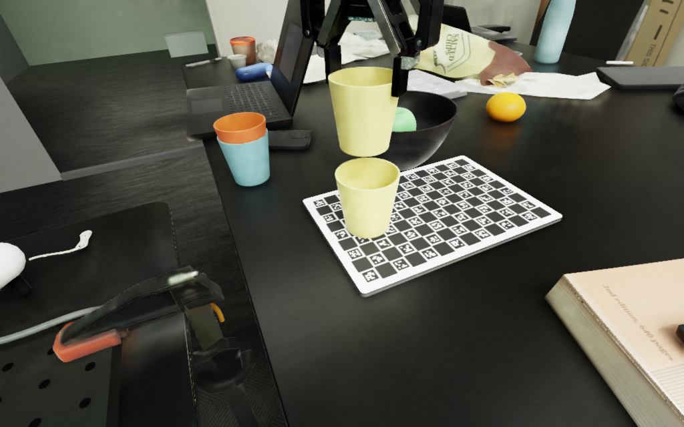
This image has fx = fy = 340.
Depth comparison of the yellow cup at pixel (357, 125) and point (247, 178): the farther is point (247, 178).
Of point (114, 401) and point (376, 267), the more distant from the viewpoint is point (376, 267).
The camera sees the checkerboard calibration board at pixel (483, 213) at a depth of 46.3 cm.
Along the camera's viewing axis, point (574, 34) is 157.5 cm out.
From the yellow cup at pixel (357, 125) to point (574, 34) it is 177.9 cm.
Between point (180, 385) and point (523, 237), the more distant from the lens is point (523, 237).
